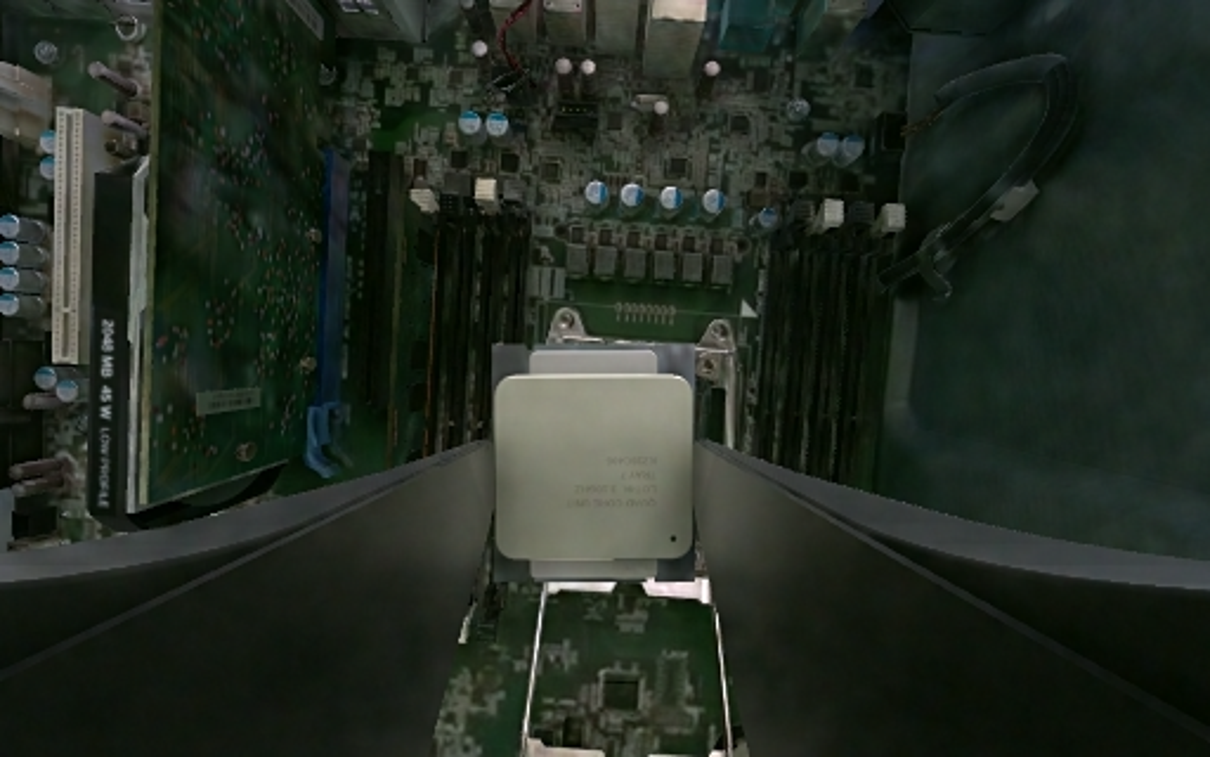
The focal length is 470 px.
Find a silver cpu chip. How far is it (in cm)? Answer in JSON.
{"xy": [594, 505], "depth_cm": 9.9}
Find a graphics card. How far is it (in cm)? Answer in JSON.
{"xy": [228, 325], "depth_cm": 12.3}
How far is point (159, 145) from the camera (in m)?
0.101
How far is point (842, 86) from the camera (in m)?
0.169
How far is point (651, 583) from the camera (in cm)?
16.6
